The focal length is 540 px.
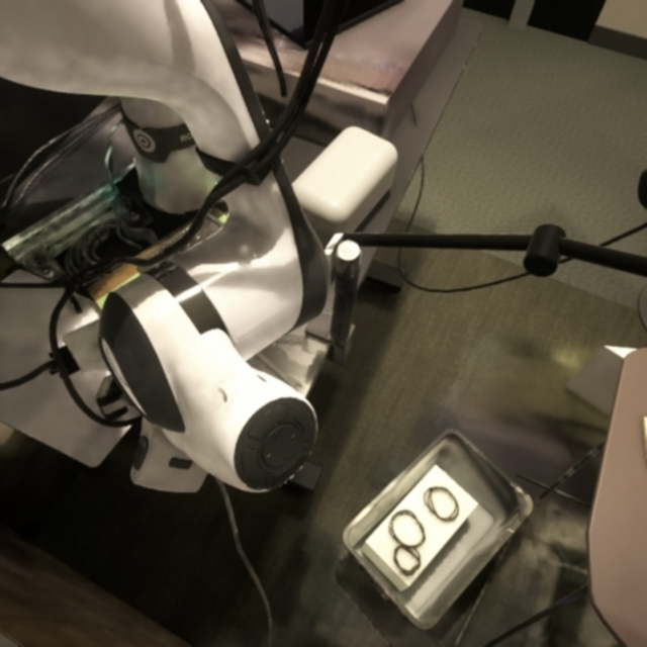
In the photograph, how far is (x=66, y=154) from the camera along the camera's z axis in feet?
3.089

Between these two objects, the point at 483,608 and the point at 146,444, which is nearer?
the point at 146,444

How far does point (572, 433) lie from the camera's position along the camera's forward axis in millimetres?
1591

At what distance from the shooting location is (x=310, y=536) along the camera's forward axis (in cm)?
143.4

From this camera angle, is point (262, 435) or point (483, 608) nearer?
point (262, 435)

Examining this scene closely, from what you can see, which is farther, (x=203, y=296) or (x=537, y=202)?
(x=537, y=202)

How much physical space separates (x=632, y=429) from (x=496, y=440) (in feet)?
2.646

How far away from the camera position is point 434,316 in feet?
5.884

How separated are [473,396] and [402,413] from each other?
23.0cm

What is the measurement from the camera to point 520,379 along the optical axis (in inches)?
66.09

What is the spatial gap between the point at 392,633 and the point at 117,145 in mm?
1263

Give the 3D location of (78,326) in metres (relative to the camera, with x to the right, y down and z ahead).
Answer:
(-0.327, 0.003, 0.715)

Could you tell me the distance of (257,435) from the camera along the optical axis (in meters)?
0.353

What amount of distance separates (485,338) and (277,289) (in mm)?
1479

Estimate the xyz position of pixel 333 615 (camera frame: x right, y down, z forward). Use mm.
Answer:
(24, 730, 1339)

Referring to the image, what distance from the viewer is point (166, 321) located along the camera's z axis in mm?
351

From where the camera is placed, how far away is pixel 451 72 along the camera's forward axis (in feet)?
3.539
